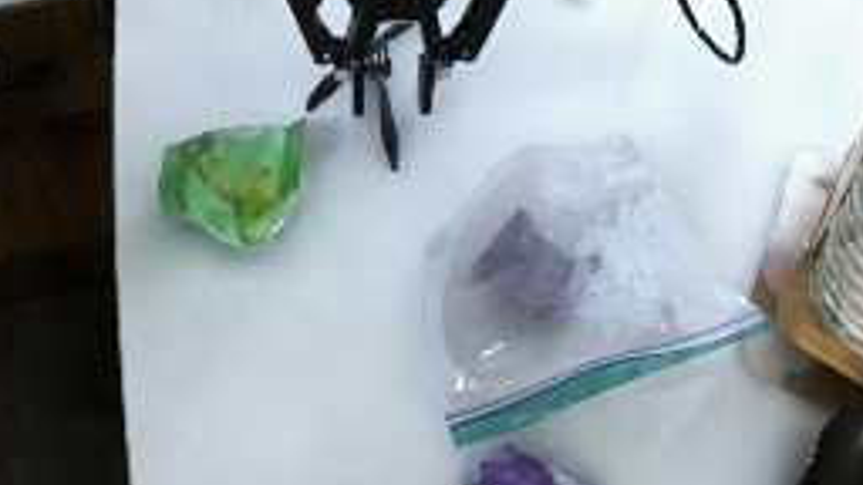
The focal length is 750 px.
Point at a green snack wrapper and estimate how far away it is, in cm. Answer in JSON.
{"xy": [261, 186], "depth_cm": 42.8}
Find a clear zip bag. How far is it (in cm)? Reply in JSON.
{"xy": [537, 264], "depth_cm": 36.1}
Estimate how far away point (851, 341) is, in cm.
32.4
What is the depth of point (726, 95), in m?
0.538
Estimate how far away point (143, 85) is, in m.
0.552
